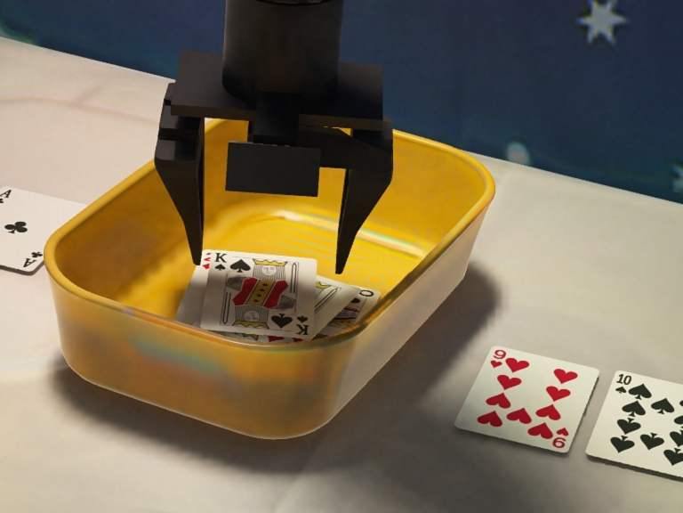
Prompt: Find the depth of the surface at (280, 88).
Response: roughly 104.0 cm

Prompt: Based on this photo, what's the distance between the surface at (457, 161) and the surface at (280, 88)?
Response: roughly 17.1 cm

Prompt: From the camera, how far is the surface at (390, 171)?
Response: roughly 105.9 cm

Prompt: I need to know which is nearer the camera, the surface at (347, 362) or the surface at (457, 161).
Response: the surface at (347, 362)

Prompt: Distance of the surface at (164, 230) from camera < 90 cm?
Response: no

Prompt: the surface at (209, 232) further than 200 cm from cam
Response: no

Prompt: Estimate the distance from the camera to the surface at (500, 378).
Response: roughly 109.3 cm

